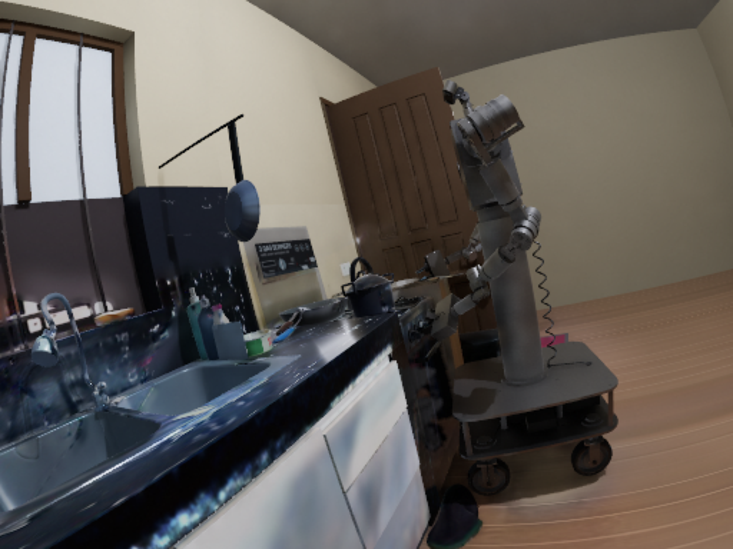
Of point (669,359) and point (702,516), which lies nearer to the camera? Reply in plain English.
Should be point (702,516).
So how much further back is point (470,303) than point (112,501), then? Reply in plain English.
Around 84.0 cm, I think.
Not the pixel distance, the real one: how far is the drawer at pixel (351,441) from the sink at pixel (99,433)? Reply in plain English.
Around 64.1 cm.
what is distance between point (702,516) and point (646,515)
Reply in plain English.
Somewhere around 20.4 cm.
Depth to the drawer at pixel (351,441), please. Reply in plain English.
Maybe 78.8 cm.
